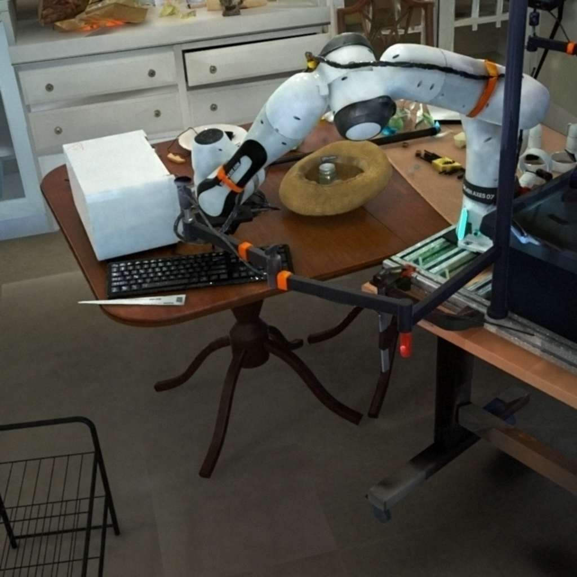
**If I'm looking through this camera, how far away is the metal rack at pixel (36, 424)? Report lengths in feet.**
7.2

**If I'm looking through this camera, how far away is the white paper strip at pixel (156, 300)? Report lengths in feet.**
6.5

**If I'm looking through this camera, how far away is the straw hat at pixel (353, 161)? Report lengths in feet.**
7.9

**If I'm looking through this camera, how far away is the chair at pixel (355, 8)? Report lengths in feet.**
12.4

